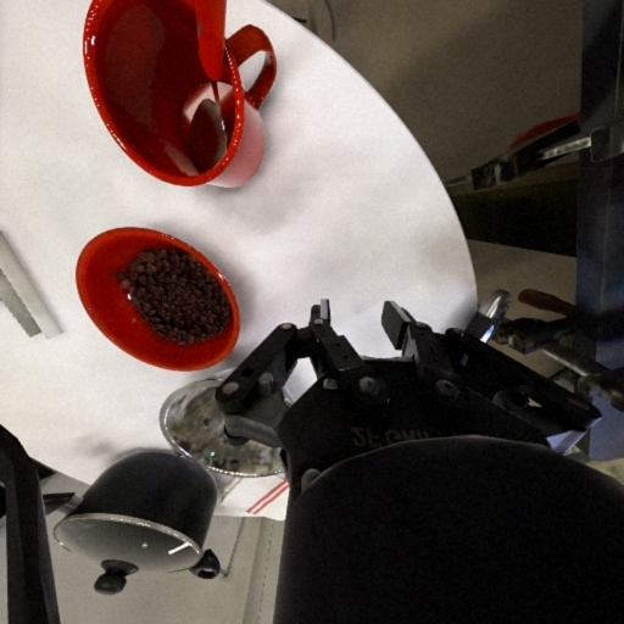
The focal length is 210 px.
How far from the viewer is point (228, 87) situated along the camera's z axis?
0.177 meters

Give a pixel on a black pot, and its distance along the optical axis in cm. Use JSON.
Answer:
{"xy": [191, 499], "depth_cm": 38.2}

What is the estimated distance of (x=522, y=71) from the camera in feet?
2.221

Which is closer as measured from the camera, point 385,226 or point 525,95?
point 385,226

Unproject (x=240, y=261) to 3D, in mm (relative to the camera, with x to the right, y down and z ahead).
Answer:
(-85, -60, 245)

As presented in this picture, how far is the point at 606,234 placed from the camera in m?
0.154

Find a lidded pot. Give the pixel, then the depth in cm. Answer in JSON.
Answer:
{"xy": [101, 538], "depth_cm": 32.3}

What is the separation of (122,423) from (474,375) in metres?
0.553

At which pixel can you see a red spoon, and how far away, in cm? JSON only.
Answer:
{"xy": [211, 32], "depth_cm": 9.8}

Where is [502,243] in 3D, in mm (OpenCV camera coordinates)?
(313, -113, 337)

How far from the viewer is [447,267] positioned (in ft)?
0.792

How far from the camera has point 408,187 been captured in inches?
8.15

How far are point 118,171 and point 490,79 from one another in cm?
112.2

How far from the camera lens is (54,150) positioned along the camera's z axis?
0.664ft

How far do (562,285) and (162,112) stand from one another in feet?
5.092

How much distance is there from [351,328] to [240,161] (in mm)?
215

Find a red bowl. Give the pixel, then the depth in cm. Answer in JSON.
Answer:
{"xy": [112, 313], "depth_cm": 23.5}

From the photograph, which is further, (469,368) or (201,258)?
(201,258)

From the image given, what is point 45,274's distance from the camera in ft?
0.854

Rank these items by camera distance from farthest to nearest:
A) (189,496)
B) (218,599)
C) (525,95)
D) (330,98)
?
(218,599) > (525,95) > (189,496) > (330,98)

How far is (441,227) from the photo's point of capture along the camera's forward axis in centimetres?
22.2
